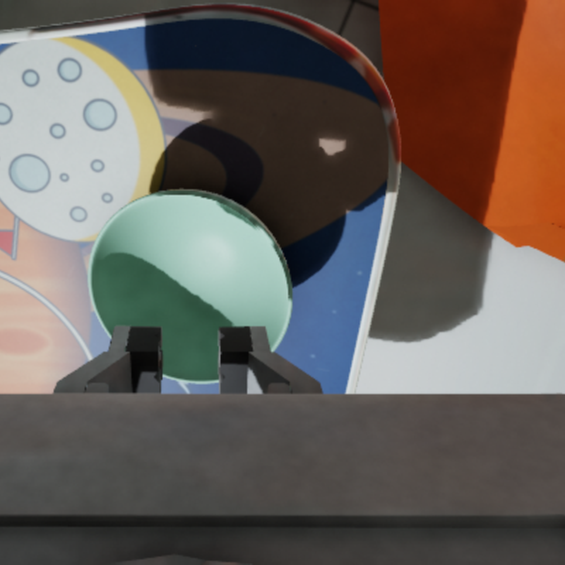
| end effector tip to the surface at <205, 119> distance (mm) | 84 |
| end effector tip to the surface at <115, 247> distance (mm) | 56 |
